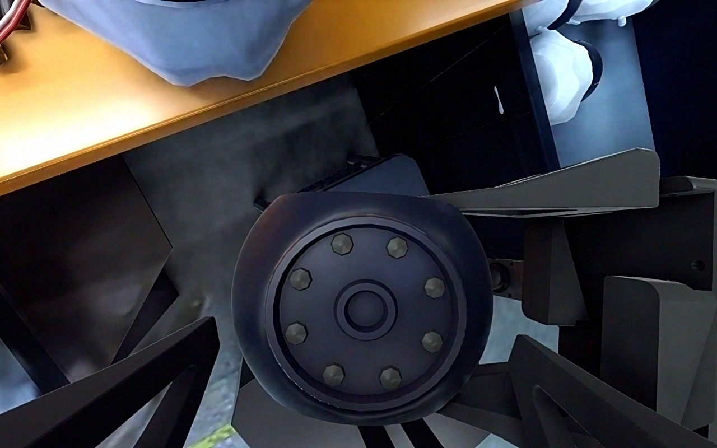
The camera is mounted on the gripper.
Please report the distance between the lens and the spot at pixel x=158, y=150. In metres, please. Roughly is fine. 0.85 m
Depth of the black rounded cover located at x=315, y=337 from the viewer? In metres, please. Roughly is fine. 0.09 m
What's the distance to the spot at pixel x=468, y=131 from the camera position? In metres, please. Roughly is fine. 0.57 m
